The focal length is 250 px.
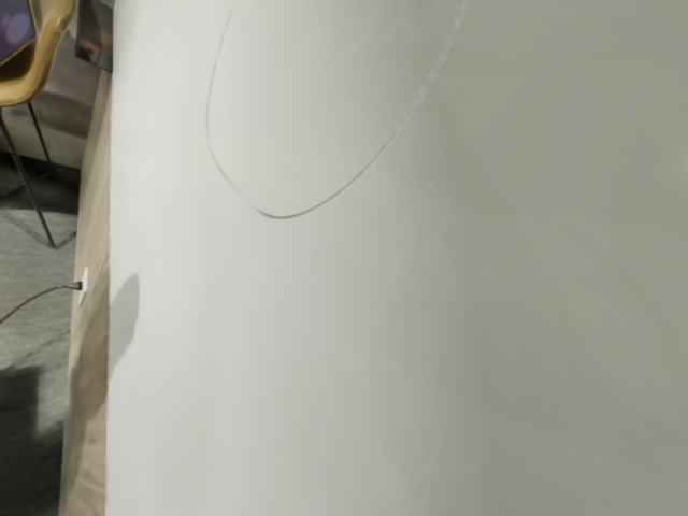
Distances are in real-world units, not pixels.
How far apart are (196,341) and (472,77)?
0.25 m

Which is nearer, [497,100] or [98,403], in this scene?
[497,100]

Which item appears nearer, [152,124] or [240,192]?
[240,192]

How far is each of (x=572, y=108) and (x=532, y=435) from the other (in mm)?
90

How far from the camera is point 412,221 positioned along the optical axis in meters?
0.10

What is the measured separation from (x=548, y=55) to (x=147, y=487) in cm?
45.6

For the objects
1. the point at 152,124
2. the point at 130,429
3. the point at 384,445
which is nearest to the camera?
the point at 384,445

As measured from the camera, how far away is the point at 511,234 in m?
0.07

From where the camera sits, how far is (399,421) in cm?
9.3

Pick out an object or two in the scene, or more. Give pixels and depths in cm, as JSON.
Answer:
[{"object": "yellow chair", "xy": [33, 75], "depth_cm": 63.0}]

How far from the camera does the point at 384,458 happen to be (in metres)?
0.10

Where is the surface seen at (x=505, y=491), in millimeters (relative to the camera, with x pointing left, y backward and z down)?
(-46, -71, 67)

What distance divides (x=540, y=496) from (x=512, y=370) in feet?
0.10

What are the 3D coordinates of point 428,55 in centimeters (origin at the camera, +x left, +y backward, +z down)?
(-3.2, -9.6, -7.8)

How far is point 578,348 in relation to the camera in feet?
0.21

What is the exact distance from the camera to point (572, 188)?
67 mm

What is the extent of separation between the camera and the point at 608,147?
6.3 cm

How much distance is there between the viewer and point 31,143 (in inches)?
46.34
